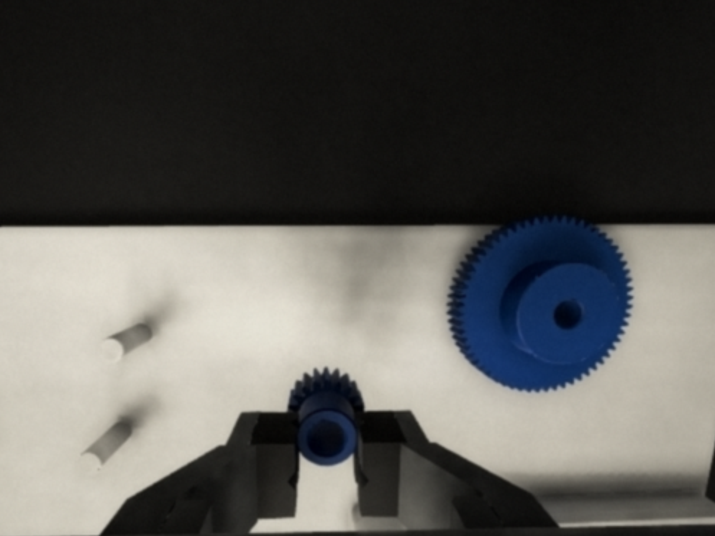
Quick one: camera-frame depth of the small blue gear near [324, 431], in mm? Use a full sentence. Seen from the camera, the small blue gear near [324, 431] lies at a depth of 90 millimeters.
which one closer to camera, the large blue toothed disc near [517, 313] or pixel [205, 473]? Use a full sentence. Looking at the large blue toothed disc near [517, 313] and pixel [205, 473], the camera sits closer to pixel [205, 473].
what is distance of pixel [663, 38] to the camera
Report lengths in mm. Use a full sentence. The distance between the camera and pixel [663, 38] comes out to 140 millimeters.
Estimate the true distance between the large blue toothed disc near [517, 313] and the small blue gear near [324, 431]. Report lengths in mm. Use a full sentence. A straight line from the large blue toothed disc near [517, 313] to the small blue gear near [324, 431] would be 70 millimeters long.
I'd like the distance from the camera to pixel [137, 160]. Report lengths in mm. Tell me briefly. The camera is separated from pixel [137, 160] by 116 millimeters.
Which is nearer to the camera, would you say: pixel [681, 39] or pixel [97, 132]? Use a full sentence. Of pixel [97, 132] and pixel [681, 39], the one nearer the lens is pixel [97, 132].
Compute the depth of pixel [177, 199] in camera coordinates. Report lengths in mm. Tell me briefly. The picture puts pixel [177, 199] at a depth of 119 millimeters.
